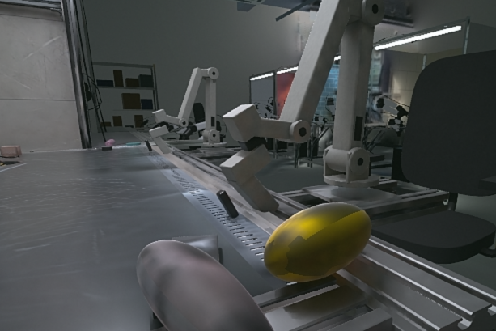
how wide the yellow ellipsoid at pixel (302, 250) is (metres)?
0.044

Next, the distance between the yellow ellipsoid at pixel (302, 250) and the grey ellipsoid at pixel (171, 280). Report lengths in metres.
0.071

